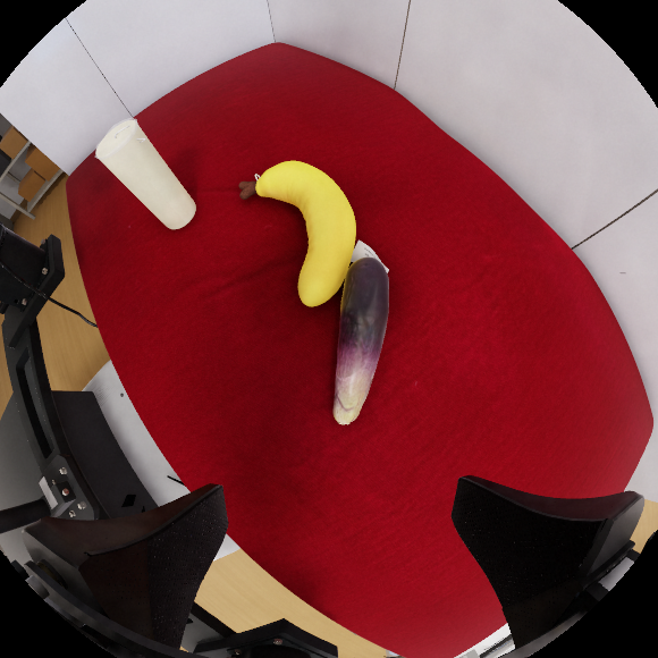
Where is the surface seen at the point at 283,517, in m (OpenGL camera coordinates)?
(-0.047, -0.200, -0.238)

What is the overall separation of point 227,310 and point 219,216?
0.404 ft

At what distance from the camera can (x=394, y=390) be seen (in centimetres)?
26.1

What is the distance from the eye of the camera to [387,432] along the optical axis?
0.25 metres

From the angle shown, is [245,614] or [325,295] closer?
[325,295]

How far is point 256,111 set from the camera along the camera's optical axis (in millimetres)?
332

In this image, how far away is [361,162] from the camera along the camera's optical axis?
30.7 centimetres

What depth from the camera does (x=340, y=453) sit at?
9.88 inches

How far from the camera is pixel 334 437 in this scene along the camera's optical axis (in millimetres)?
254

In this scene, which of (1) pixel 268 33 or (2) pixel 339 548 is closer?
(2) pixel 339 548

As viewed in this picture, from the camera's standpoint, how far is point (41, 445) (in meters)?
0.21

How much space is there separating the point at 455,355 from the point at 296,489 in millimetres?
214

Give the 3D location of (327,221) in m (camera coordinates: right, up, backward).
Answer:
(-0.001, 0.099, -0.240)

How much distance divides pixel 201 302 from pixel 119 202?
256 millimetres

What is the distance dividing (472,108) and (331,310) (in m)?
0.37

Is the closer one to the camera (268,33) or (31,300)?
(31,300)

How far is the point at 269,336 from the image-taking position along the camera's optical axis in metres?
0.27
